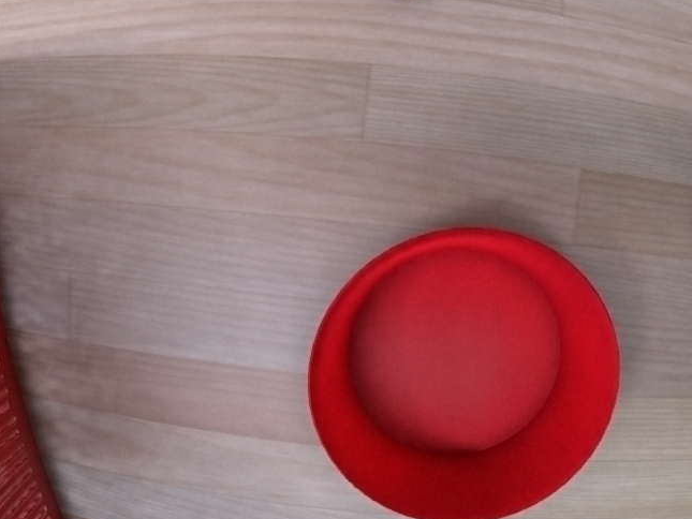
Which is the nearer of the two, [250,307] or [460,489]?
[460,489]

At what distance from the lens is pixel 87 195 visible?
0.256 meters

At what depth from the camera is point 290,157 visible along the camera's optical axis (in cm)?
24.6

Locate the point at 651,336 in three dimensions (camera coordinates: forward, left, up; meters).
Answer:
(0.241, -0.147, -0.037)

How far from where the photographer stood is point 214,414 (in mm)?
262

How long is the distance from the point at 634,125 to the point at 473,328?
122mm

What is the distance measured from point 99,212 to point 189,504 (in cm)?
15.5

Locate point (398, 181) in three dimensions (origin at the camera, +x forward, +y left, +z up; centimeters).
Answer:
(24.4, -2.3, 3.4)

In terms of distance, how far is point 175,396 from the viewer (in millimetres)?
263

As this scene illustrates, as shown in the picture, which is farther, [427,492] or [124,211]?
[124,211]

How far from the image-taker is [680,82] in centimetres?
22.7

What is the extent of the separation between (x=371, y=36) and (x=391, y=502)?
0.199 metres

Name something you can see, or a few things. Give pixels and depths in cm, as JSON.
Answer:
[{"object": "red bowl", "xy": [420, 424], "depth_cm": 25.1}]

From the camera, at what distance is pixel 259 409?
0.853 feet

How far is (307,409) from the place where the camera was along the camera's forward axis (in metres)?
0.258

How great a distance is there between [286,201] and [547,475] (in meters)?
0.164

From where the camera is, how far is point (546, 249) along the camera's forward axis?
195 millimetres

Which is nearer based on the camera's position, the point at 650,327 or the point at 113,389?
the point at 650,327
